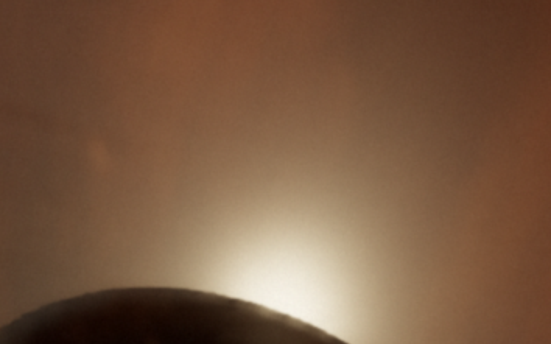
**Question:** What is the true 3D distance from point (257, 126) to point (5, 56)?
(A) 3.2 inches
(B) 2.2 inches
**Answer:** (B)

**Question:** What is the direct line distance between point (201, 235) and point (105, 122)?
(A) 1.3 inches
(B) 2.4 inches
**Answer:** (A)

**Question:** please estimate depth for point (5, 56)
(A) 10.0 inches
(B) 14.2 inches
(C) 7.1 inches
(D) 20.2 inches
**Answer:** (A)

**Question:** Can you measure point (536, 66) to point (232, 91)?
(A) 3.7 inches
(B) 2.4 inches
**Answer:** (B)

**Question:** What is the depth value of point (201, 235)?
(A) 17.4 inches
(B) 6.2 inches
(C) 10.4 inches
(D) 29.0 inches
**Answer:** (C)

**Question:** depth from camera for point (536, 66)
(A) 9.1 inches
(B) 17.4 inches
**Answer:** (A)

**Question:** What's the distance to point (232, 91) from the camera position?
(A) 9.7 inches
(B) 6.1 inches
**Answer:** (A)

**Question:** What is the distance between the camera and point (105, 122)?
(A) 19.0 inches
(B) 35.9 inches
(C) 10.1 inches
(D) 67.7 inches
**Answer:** (C)

